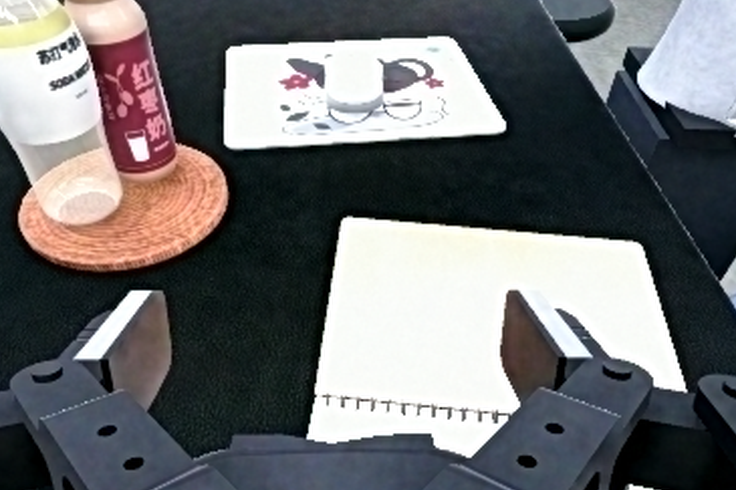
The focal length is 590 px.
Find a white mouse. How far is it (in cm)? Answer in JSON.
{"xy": [351, 89], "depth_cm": 54.8}
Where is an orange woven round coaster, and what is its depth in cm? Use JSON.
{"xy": [194, 184], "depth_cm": 47.3}
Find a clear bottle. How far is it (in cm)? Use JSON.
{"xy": [65, 144], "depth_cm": 38.0}
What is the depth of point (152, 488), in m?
0.070
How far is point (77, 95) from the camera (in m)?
0.367
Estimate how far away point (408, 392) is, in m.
0.337
